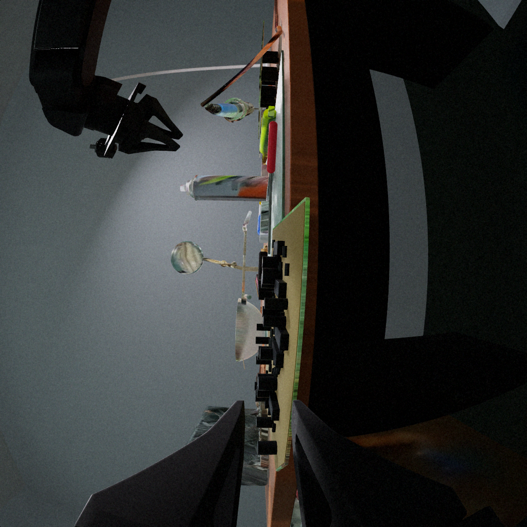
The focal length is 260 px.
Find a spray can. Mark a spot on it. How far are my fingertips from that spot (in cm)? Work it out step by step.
Where the fingertips would meet: at (268, 411), depth: about 9.4 cm
Spray can: at (240, 187), depth: about 42.0 cm
Forward = object depth - fingertip depth = 42.0 - 9.4 = 32.6 cm
Right of the fingertips: about -4.2 cm
Down from the fingertips: about -19.0 cm
Straight-line distance = sqrt(forward^2 + right^2 + down^2) = sqrt(32.6^2 + (-4.2)^2 + (-19.0)^2) = 38.0 cm
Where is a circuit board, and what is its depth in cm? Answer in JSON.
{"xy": [280, 301], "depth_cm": 12.1}
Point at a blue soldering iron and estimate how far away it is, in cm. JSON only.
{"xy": [234, 108], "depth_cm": 33.4}
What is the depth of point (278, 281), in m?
0.132
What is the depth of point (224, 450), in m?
0.050
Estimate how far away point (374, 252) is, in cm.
74.6
